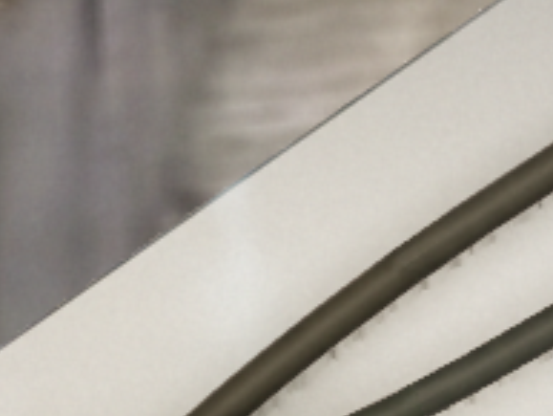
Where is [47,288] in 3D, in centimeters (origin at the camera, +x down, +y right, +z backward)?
(5.8, -16.7, -110.9)

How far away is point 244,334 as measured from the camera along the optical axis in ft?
1.083

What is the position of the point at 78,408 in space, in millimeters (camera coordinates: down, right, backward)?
(43, -43, -333)

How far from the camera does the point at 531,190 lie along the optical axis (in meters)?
0.317

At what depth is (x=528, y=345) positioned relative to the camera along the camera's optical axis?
312 millimetres

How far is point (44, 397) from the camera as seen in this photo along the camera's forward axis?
33.5 centimetres

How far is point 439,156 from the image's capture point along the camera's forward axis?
330 mm

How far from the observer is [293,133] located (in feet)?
3.611

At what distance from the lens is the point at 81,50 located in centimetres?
113.8

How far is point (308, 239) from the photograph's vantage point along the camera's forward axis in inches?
13.05

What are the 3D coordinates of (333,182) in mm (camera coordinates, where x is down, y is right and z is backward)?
(-6, 12, -333)

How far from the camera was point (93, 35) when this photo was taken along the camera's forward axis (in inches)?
44.84
